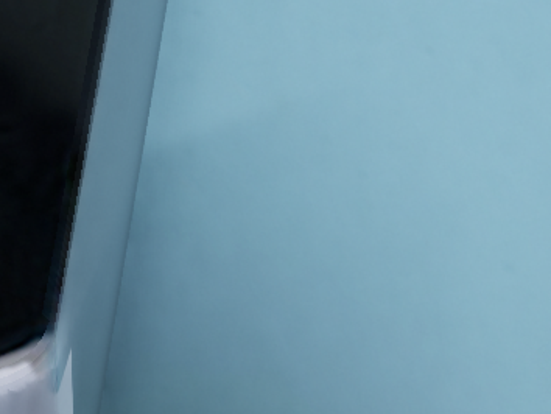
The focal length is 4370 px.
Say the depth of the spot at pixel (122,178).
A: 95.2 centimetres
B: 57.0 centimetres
B
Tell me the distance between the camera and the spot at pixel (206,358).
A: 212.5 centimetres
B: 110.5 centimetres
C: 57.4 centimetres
C
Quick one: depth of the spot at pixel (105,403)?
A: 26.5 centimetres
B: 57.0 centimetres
B
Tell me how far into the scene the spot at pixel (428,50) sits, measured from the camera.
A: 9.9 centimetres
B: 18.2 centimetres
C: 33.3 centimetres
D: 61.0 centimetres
D
